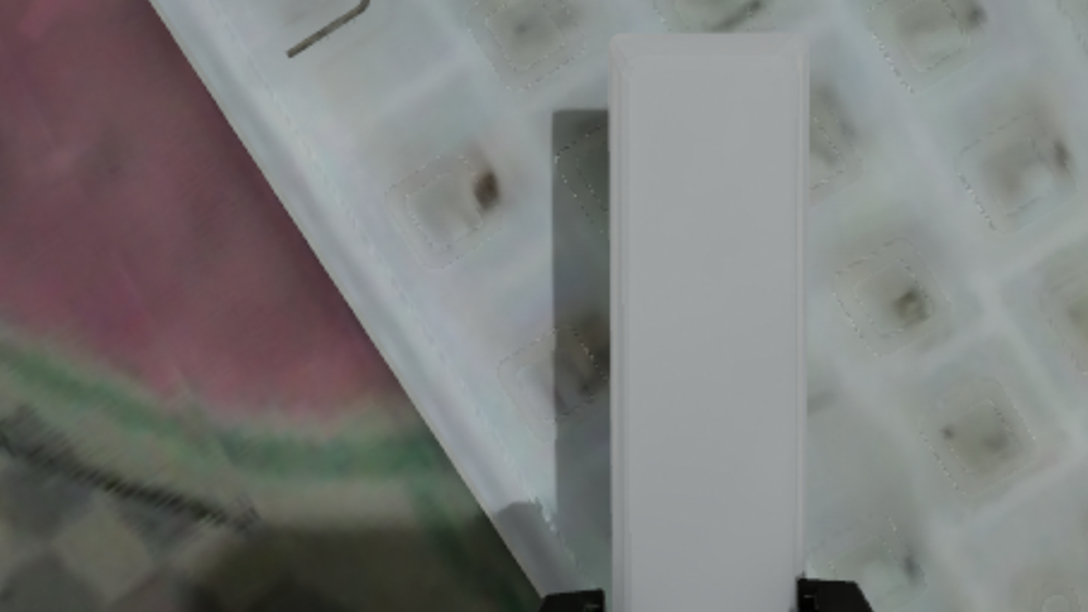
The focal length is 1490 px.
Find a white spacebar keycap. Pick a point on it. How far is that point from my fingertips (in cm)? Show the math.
Where the fingertips would meet: at (709, 603), depth ≈ 12.3 cm
White spacebar keycap: at (707, 418), depth ≈ 11.8 cm
Ahead = object depth - fingertip depth = 11.8 - 12.3 = -0.5 cm
Right of the fingertips ≈ 0.0 cm
Down from the fingertips ≈ -1.6 cm
Distance = sqrt(ahead^2 + right^2 + down^2) = sqrt((-0.5)^2 + 0.0^2 + (-1.6)^2) = 1.7 cm
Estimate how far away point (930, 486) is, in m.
0.177
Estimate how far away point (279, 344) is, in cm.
18.4
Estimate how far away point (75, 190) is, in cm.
18.2
